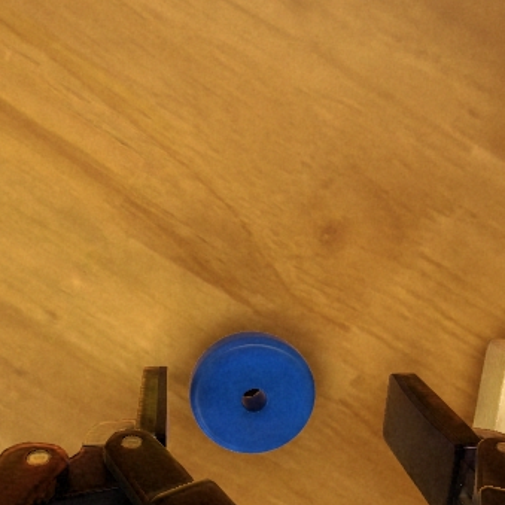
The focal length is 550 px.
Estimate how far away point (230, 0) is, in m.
0.148
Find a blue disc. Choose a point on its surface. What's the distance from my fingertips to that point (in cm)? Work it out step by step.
Where the fingertips would meet: at (272, 391), depth ≈ 16.6 cm
Blue disc: at (288, 405), depth ≈ 16.5 cm
Forward = object depth - fingertip depth = 16.5 - 16.6 = -0.1 cm
Right of the fingertips ≈ 0.4 cm
Down from the fingertips ≈ 0.4 cm
Straight-line distance = √(forward² + right² + down²) = √((-0.1)² + 0.4² + 0.4²) = 0.6 cm
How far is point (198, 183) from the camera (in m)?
0.159
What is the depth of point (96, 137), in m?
0.155
